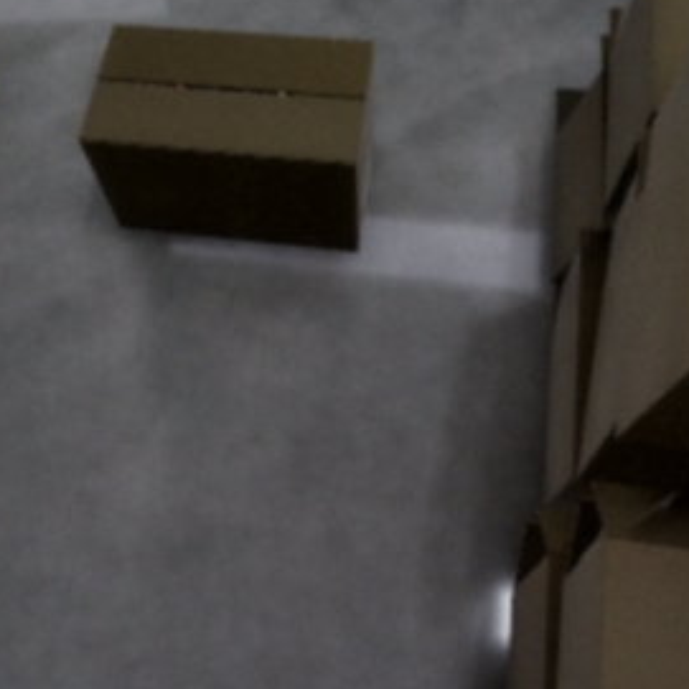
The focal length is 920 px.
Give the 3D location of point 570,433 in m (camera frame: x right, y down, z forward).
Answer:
(0.119, 0.046, 0.515)

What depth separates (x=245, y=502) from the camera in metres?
0.592

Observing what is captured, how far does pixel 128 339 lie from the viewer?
634 millimetres

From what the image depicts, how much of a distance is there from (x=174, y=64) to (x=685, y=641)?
42.7 cm

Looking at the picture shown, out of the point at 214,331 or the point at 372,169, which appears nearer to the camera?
the point at 214,331

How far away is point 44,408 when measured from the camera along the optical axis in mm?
616

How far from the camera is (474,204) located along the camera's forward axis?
26.29 inches

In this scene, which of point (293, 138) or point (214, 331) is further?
point (214, 331)

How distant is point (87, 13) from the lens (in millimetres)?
746

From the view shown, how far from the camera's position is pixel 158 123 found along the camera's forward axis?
1.843ft

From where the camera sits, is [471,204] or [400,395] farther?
[471,204]

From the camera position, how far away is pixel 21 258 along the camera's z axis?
65.9 centimetres

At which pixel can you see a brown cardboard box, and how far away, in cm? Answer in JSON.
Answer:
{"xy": [280, 186], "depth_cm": 58.1}

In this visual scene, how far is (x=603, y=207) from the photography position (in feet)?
1.821

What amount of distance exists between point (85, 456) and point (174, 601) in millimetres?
109

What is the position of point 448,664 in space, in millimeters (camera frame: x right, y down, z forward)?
(57, 179, 557)

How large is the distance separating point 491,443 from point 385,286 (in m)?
0.127

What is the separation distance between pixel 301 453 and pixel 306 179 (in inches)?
6.90
